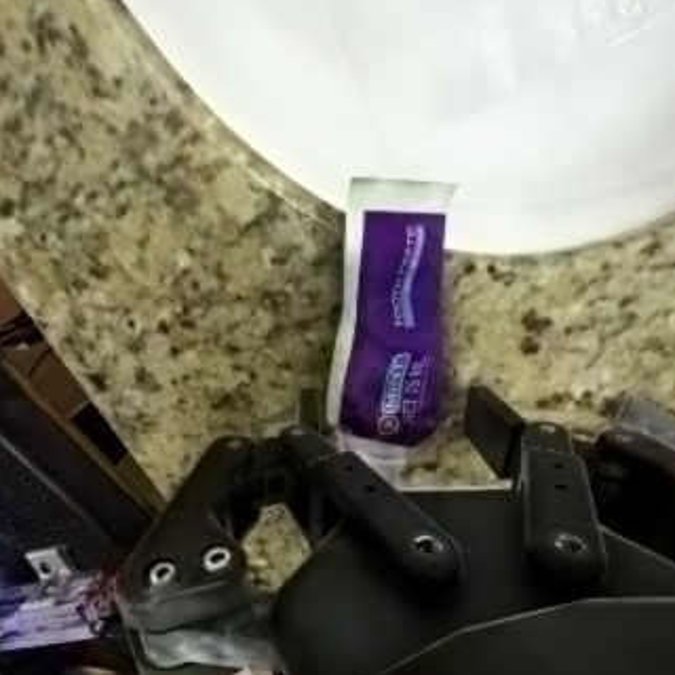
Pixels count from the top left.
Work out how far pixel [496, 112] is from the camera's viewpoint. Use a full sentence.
From where the picture was taken, pixel [496, 112] is about 287 millimeters away.
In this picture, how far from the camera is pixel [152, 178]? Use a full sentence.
The distance from the camera to pixel [152, 178] is 161 millimeters.
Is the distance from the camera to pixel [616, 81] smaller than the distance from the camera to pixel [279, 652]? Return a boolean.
false
